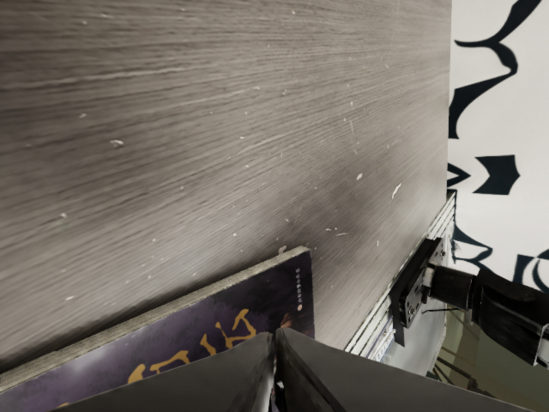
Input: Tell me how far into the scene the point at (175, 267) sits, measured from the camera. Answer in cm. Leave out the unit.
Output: 11.7
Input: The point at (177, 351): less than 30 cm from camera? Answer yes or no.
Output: Yes.
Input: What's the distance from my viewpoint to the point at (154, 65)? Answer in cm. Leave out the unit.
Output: 9.9
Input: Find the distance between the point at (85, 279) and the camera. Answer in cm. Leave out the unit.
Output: 9.3
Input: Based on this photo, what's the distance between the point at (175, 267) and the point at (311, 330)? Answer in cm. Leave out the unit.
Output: 14.8
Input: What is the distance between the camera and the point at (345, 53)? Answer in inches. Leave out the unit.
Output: 7.4
